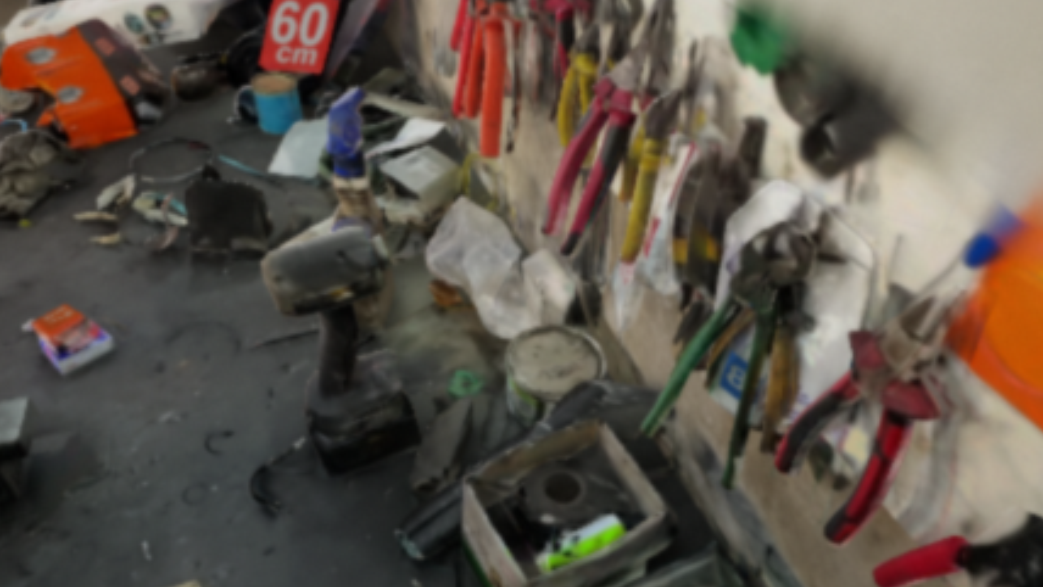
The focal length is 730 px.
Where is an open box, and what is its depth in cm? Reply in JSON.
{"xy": [517, 583], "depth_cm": 56.3}
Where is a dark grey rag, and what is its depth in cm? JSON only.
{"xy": [42, 164], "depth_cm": 101.4}
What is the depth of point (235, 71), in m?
1.25
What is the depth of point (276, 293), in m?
0.56
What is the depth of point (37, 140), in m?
1.04
